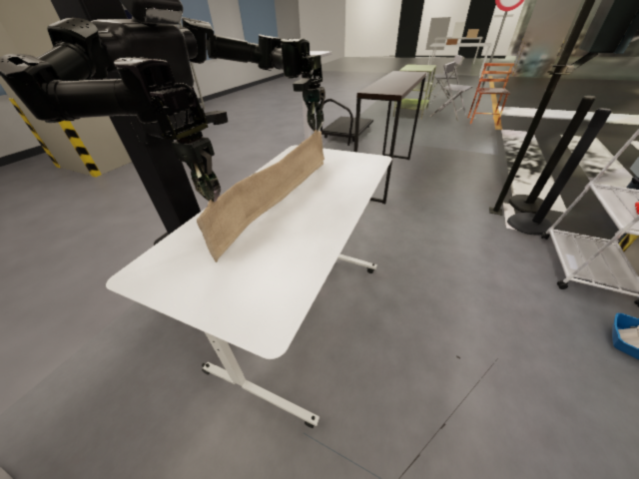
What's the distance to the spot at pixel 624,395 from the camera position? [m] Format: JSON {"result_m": 1.2}
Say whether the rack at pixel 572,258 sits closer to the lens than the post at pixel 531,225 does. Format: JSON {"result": true}
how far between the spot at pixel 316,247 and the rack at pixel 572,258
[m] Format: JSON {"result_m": 1.9}
